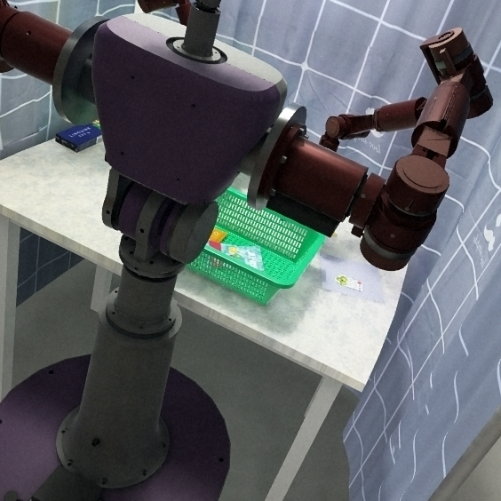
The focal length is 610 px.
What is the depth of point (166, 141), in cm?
89.9
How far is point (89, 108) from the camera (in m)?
1.005
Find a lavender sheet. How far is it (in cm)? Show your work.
Location: (351, 266)
Edge pixels: (321, 270), (380, 285)
Apparent size = √((380 − 321)² + (285 − 270)²) = 61 px
Real size ≈ 15.7 cm
Distance = focal length × real size ÷ apparent size = 610 × 15.7 ÷ 61 = 157.0 cm
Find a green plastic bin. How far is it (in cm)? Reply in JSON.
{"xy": [250, 287], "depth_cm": 130.4}
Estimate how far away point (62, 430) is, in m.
1.411
